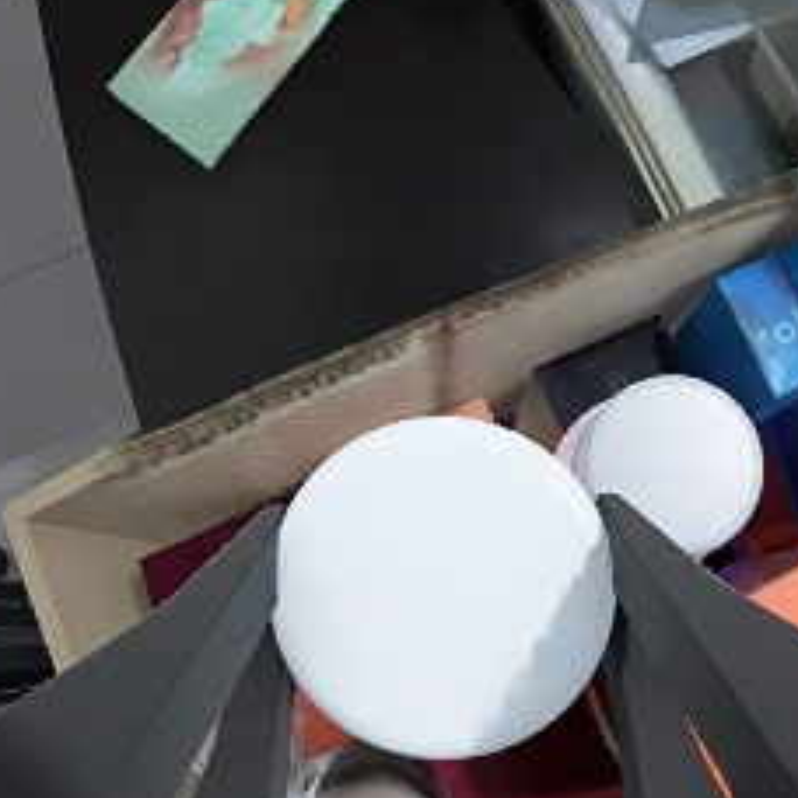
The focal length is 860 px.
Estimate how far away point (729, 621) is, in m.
0.08
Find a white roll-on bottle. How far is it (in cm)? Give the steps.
Location: (425, 589)
Edges: (444, 417), (444, 759)
Size in pixels = 759 - 417 = 342 px
Actual size ≈ 4.5 cm
Distance = focal length · actual size / size in pixels = 860 · 4.5 / 342 = 11.3 cm
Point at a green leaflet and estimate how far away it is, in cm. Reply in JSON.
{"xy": [243, 54], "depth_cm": 44.6}
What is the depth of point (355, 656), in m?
0.10
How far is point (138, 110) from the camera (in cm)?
43.7
